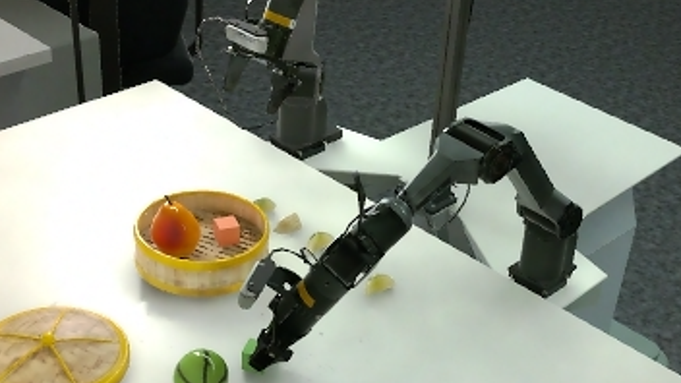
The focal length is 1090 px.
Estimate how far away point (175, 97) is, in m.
2.291
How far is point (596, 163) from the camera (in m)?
2.264
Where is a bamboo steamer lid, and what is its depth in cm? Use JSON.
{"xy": [45, 368], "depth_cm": 151.8}
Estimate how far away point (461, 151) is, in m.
1.523
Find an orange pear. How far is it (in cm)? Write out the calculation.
Position in the image: (177, 225)
Opposite edges: (153, 218), (198, 241)
Apparent size = sqrt((198 - 153)^2 + (241 - 218)^2) = 51 px
Real size: about 8.1 cm
Distance from the camera = focal length * real size / apparent size = 1090 * 8.1 / 51 = 173.1 cm
